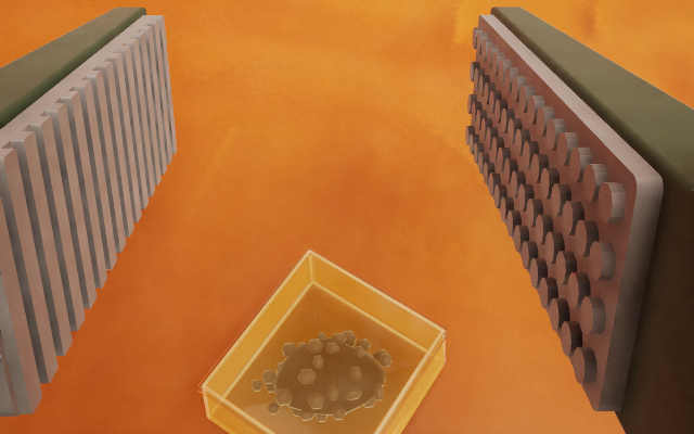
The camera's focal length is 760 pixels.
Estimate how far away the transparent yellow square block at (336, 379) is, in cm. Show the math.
True size ~ 3.1 cm
Endpoints: (247, 323), (407, 424)
Size in pixels = sqrt((407 - 247)**2 + (424 - 323)**2) = 189 px
Distance = focal length * true size / size in pixels = 760 * 3.1 / 189 = 12.5 cm
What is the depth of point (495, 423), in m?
0.13
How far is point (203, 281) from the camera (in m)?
0.14
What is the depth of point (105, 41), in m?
0.10
